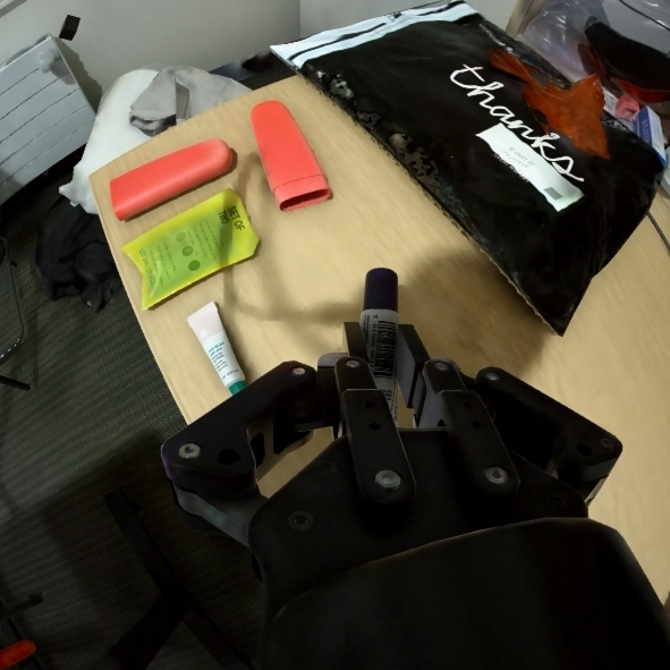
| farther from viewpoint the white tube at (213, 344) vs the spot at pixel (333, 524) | white tube at (213, 344) |
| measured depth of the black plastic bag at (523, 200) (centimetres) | 26.1 |
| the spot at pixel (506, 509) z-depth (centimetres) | 7.4 |
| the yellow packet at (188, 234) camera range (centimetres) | 25.6 |
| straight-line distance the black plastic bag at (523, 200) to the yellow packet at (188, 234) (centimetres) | 26.1 |
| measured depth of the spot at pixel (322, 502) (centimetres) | 7.5 |
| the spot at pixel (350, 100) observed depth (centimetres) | 29.1 |
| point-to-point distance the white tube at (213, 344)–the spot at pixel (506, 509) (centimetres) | 20.5 |
